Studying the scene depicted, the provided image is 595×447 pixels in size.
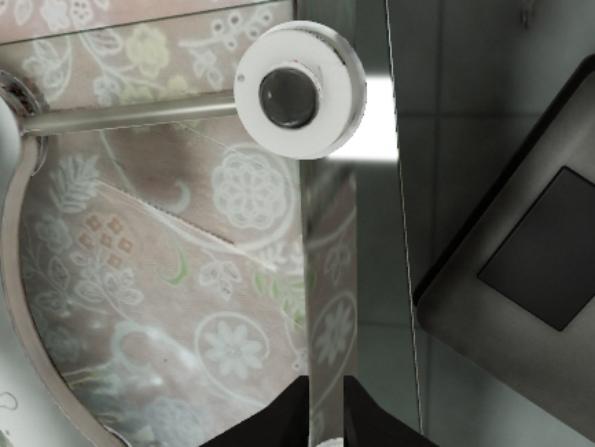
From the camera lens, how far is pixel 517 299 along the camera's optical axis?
80.1 centimetres

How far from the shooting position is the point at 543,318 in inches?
31.35

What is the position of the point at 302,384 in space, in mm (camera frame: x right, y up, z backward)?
(2, -43, -149)

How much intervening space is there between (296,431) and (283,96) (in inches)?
5.31

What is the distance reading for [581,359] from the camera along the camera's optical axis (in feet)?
2.63

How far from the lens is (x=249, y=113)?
0.759 feet

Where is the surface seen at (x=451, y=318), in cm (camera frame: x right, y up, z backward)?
(23.9, -14.7, -84.9)

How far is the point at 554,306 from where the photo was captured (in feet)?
2.58

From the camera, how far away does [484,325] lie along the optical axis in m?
0.83

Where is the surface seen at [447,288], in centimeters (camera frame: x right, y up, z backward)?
(23.1, -9.9, -84.5)

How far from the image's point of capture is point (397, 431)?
0.11 meters

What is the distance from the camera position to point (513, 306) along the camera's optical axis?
31.99 inches

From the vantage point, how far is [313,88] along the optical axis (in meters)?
0.22

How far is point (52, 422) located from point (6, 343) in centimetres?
5.1
